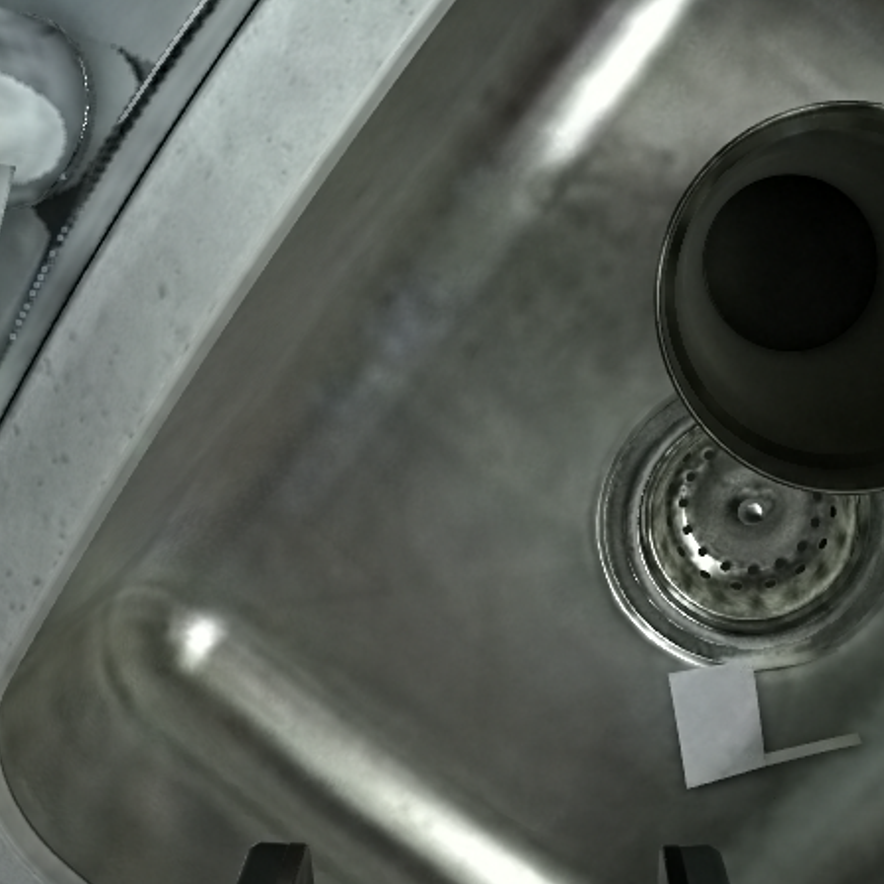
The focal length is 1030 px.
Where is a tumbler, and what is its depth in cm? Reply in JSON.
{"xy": [788, 249], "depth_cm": 34.3}
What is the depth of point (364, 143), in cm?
26.2
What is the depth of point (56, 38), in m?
0.20
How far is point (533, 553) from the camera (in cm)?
38.3
